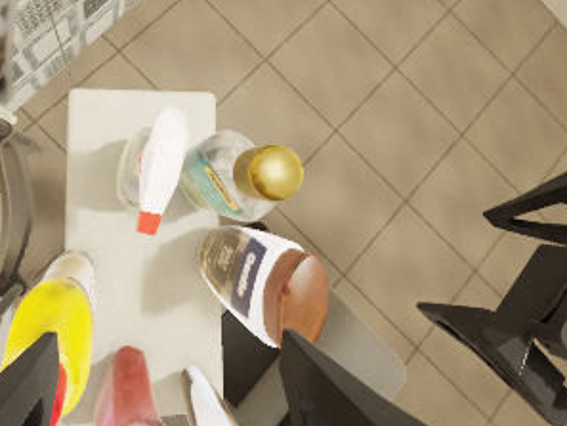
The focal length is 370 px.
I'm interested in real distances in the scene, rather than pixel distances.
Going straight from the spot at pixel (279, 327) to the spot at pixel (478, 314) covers 0.11m.
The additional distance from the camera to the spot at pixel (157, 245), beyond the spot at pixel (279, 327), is 0.16m.
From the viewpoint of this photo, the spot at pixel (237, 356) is 0.85m away.
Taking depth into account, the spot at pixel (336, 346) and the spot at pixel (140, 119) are 0.72m apart.
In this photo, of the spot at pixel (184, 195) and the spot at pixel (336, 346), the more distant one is the spot at pixel (336, 346).
